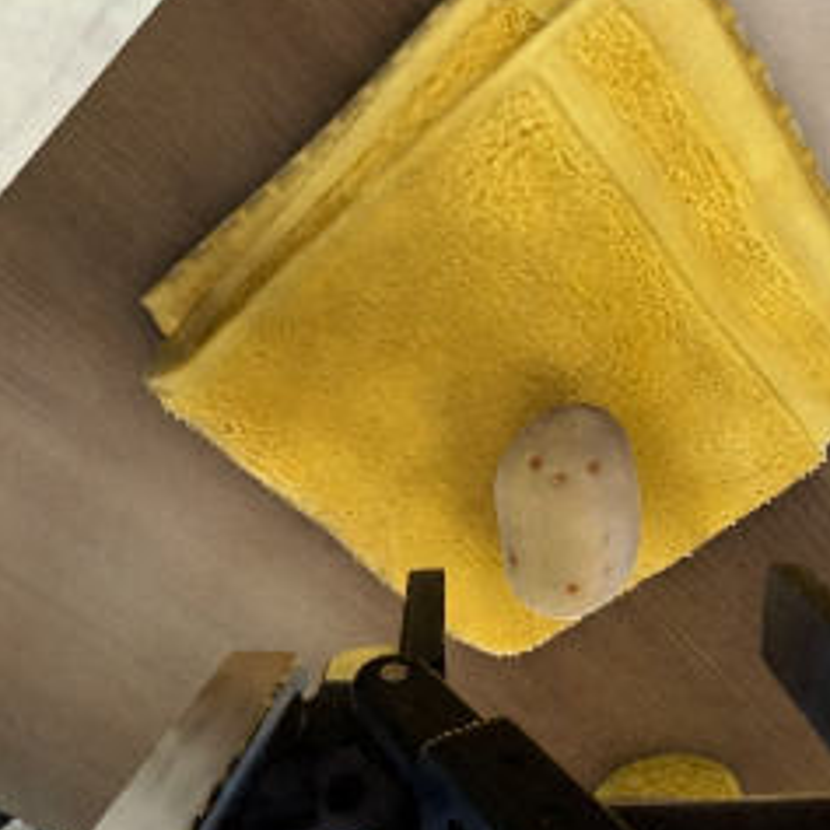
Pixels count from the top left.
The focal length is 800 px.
dist the yellow towel @ column 523, row 159 to the beige oval toy @ column 576, row 502 (cm): 8.6
the beige oval toy @ column 576, row 502 actual length (cm): 5.6
estimated width of the beige oval toy @ column 576, row 502 (cm): 3.8
camera range to the beige oval toy @ column 576, row 502 (cm): 19.8
